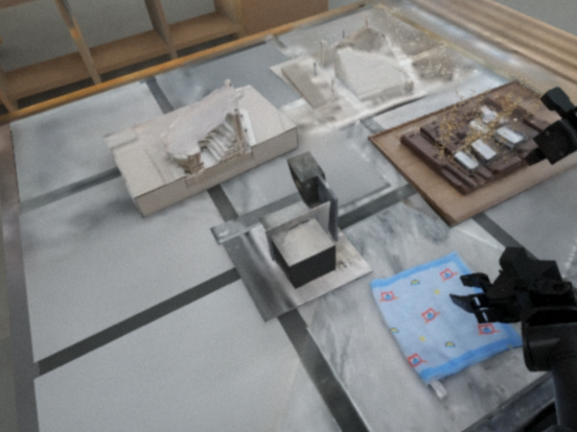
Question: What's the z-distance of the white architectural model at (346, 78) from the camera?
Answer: 1603 millimetres

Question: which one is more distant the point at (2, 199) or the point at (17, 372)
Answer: the point at (2, 199)

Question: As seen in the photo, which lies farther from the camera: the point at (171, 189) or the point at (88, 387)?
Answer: the point at (171, 189)

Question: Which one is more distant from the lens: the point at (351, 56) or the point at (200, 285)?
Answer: the point at (351, 56)

